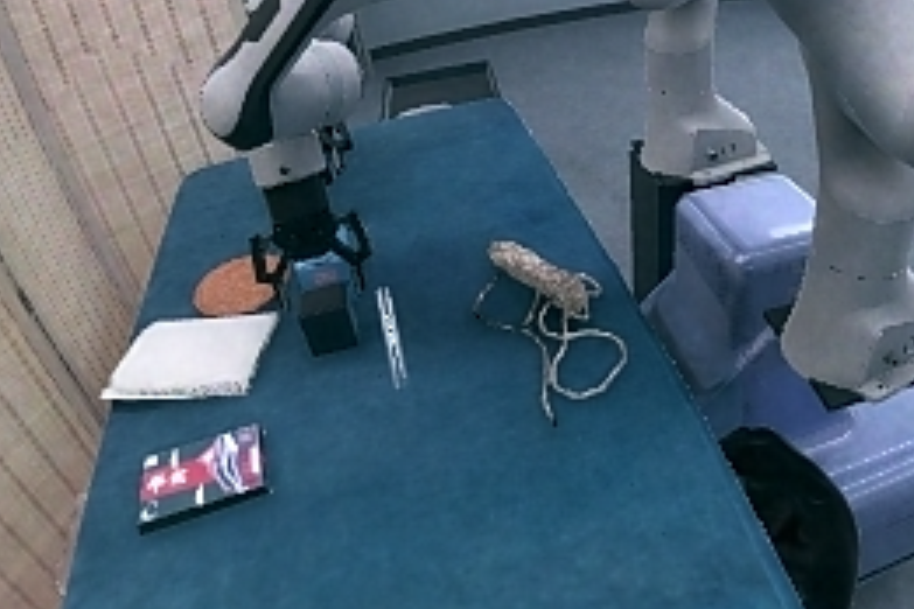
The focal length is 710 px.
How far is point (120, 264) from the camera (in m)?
1.503
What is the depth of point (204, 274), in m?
1.118
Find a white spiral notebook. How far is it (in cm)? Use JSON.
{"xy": [190, 351], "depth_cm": 93.0}
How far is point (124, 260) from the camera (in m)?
1.503
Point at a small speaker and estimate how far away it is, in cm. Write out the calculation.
Location: (323, 323)
Edges: (319, 287), (336, 353)
Apparent span = sqrt((336 - 319)^2 + (353 - 287)^2) = 68 px
Real span ≈ 8.6 cm
Depth = focal length * real span / apparent span = 710 * 8.6 / 68 = 89.8 cm
